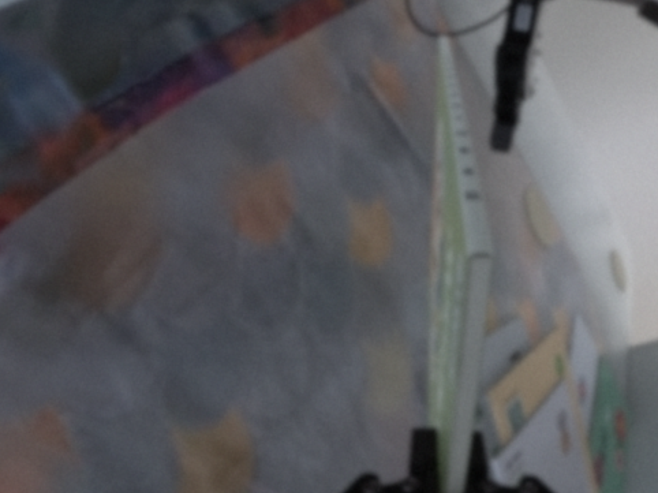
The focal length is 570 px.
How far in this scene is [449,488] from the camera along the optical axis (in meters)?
0.14

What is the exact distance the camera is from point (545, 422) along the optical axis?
17.72 inches

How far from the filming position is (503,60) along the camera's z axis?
0.39 m

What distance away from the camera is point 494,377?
17.40 inches

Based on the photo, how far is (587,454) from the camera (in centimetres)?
52.5

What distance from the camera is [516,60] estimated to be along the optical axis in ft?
1.32

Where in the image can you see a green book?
[464,292]

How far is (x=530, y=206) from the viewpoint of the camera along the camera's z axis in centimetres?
62.4
